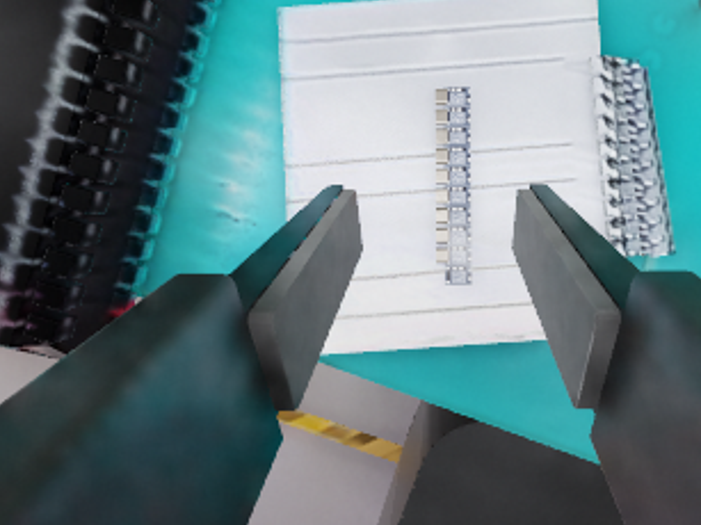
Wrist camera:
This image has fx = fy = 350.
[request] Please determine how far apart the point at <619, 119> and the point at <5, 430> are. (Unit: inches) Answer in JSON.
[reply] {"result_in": 9}
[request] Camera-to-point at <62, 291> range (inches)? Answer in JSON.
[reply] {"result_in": 8}
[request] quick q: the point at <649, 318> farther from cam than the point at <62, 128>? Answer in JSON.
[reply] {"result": false}
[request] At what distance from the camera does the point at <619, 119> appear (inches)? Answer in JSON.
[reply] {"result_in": 6}
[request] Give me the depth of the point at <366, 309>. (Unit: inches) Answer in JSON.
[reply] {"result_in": 8}
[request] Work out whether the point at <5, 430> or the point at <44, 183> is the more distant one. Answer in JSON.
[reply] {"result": "point at <44, 183>"}
